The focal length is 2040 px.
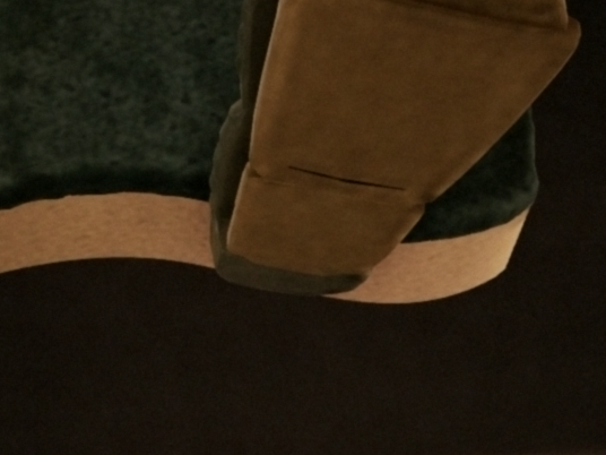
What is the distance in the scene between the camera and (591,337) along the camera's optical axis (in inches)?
26.83

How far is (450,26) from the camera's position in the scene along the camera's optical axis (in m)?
0.31

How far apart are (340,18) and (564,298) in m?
0.40

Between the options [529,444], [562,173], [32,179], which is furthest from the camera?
[562,173]

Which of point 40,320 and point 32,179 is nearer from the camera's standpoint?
point 32,179

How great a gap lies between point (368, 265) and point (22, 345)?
0.32m

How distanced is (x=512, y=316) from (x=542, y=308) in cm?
1.1

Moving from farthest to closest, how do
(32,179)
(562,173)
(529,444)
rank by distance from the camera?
(562,173) > (529,444) > (32,179)

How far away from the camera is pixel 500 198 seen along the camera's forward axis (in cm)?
37.2

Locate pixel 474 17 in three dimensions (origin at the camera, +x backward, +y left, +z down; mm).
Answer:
(-306, -26, -32)

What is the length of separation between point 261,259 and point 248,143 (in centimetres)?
2.3

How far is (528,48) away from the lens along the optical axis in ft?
1.02

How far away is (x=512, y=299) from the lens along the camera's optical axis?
0.69 meters

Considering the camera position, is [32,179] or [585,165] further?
[585,165]

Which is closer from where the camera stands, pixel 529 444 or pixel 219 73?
pixel 219 73

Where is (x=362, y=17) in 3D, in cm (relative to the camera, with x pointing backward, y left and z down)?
(-30.6, -0.9, -3.1)

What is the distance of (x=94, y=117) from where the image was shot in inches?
14.64

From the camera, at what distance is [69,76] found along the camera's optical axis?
375mm

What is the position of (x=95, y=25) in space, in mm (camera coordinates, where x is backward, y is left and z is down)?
(-381, 39, -38)

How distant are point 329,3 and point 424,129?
3.4cm

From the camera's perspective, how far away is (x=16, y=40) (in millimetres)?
378

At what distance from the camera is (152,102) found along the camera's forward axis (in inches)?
14.75

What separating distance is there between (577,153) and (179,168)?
1.218 ft
